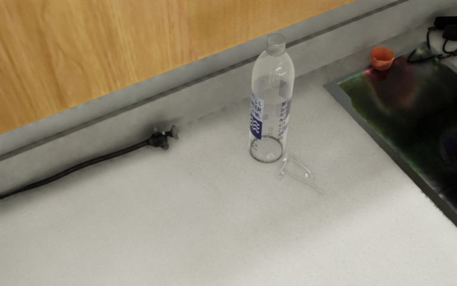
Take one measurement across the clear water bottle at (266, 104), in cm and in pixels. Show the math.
Real size ≈ 7.2 cm
Opposite edges: (250, 102), (290, 107)
Size in pixels = √((290 − 250)² + (107 − 102)²) = 40 px
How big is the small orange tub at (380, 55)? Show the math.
Real size ≈ 5.1 cm
Opposite edges: (370, 58), (393, 58)
Size in pixels = 393 − 370 = 23 px
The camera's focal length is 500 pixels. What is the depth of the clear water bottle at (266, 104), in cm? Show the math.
Distance from the camera = focal length × real size / size in pixels = 500 × 7.2 / 40 = 90.0 cm
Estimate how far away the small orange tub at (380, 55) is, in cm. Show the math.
Distance from the camera = focal length × real size / size in pixels = 500 × 5.1 / 23 = 110.9 cm
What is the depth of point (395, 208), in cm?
94.4
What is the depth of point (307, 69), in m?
1.165
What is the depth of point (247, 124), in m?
1.074
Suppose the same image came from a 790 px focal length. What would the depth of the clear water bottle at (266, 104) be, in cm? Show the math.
Distance from the camera = focal length × real size / size in pixels = 790 × 7.2 / 40 = 142.2 cm
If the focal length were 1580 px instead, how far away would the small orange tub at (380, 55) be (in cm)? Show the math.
Distance from the camera = focal length × real size / size in pixels = 1580 × 5.1 / 23 = 350.3 cm
